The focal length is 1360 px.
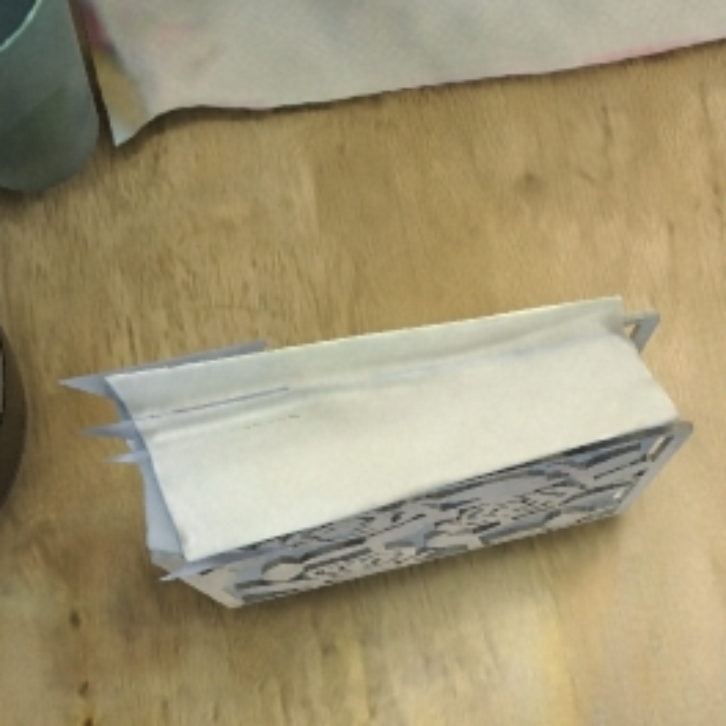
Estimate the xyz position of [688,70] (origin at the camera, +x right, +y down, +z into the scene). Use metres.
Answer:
(0.140, -0.125, 0.583)

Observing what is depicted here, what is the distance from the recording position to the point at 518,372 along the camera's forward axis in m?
0.371

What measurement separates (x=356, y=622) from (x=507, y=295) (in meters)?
0.147

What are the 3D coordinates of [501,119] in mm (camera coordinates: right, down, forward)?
(59, -103, 581)

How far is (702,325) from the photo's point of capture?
0.550m

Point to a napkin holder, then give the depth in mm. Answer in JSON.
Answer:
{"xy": [358, 411], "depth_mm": 368}

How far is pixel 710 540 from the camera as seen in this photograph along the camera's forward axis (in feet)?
1.722

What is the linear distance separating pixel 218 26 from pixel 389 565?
0.244m

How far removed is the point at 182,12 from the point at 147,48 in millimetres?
25

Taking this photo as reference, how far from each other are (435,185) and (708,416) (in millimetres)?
148

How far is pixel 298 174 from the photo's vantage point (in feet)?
1.901

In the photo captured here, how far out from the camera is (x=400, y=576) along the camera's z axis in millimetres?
528

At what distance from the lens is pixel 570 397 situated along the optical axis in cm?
36.8

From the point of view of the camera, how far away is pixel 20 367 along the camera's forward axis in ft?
1.845

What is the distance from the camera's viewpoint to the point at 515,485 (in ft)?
1.324
